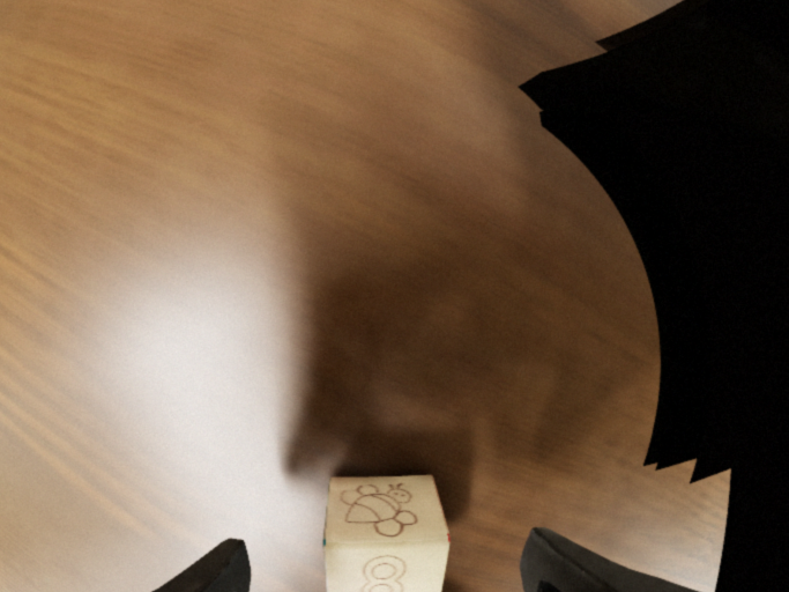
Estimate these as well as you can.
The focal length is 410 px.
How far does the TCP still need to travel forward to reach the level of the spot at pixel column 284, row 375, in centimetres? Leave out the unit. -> 2.7
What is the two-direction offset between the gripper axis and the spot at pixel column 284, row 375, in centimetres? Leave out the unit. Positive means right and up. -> (-2.7, 4.2)
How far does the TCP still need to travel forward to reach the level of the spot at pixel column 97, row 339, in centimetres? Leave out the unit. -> 2.8
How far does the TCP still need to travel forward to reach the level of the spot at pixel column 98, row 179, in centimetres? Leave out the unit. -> 2.8
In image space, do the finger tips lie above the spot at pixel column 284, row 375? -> No.
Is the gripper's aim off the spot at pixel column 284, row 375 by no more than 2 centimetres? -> No.
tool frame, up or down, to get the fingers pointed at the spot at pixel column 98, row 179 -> up
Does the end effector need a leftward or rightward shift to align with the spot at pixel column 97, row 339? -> left
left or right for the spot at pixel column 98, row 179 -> left
